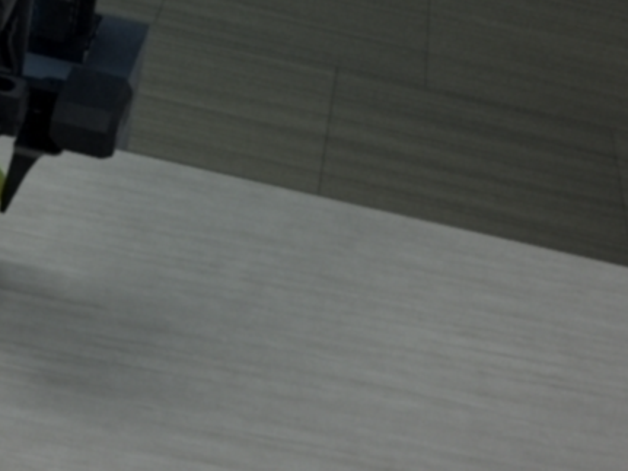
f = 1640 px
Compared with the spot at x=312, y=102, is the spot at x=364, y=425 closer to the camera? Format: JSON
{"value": true}
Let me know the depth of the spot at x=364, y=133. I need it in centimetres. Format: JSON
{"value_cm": 276}
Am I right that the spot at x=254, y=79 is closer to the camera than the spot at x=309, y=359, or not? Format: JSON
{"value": false}
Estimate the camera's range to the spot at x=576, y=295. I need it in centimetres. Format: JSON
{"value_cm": 122}
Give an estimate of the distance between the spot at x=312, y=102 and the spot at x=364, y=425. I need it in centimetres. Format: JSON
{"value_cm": 181}
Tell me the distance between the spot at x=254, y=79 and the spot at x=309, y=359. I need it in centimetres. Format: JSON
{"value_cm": 179}
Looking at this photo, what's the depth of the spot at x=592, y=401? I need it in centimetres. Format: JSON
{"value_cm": 111}
